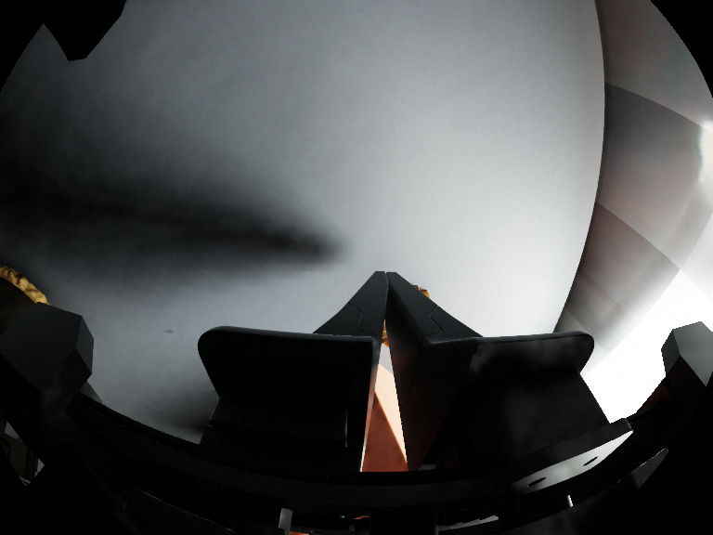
How much depth separates point (242, 20) from point (593, 97)? Measure in cm. No need to be exact.
=> 5 cm
Point (461, 228) or point (367, 218): which one is nearer the camera?
=> point (367, 218)
how far point (593, 97) from point (242, 20)
Measure in cm. No need to be exact.
=> 19 cm
What's the z-distance of point (93, 312) from the camera? Measure in cm. No need to be exact.
=> 8 cm
